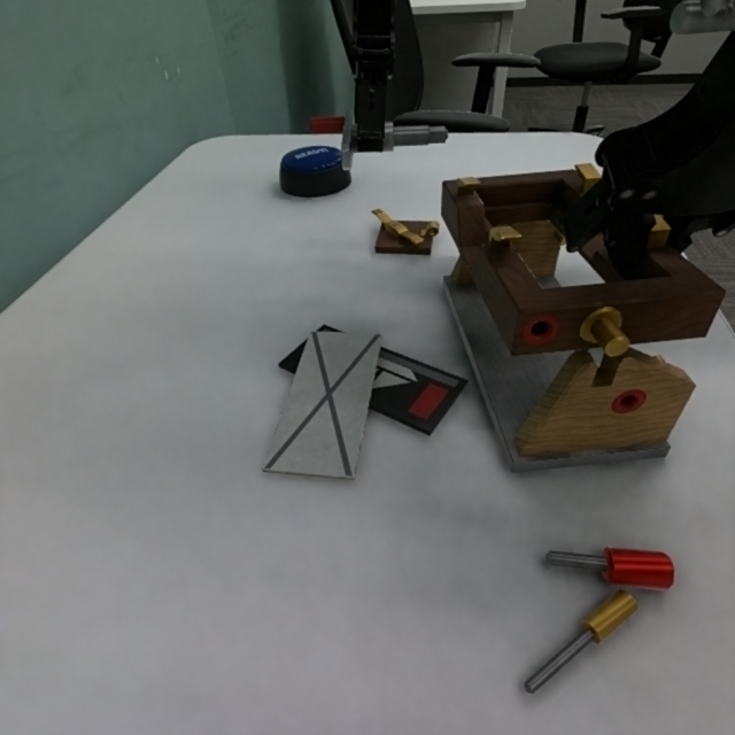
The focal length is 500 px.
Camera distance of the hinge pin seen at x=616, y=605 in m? 0.223
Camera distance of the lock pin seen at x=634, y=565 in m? 0.230
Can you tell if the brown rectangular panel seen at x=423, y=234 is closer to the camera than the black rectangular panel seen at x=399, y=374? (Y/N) N
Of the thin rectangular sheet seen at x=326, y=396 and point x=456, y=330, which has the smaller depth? thin rectangular sheet seen at x=326, y=396
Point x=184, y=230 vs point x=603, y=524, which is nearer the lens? point x=603, y=524
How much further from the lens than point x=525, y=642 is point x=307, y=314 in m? 0.193
